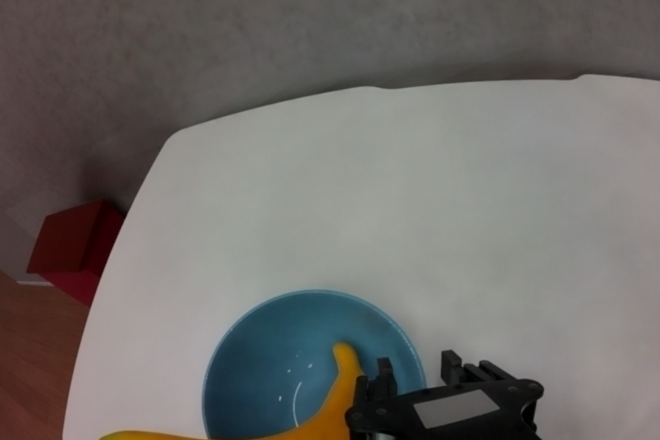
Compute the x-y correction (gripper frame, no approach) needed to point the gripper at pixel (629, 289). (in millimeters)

228 mm right, 29 mm up

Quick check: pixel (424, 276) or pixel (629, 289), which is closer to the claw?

pixel (424, 276)

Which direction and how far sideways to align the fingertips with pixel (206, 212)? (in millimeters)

224 mm left

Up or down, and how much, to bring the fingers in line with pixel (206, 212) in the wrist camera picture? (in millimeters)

113 mm up

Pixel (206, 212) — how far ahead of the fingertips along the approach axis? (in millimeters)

~221 mm

